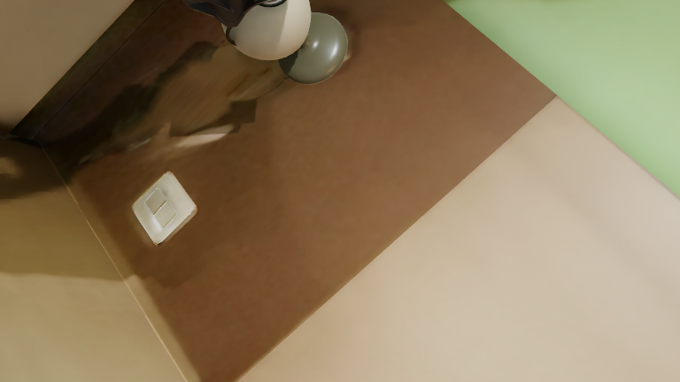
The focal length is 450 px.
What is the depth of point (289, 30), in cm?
52.3
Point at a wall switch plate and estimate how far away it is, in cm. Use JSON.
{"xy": [187, 211], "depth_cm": 66.1}
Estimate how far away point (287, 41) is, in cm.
53.4
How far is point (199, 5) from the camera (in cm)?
41.9
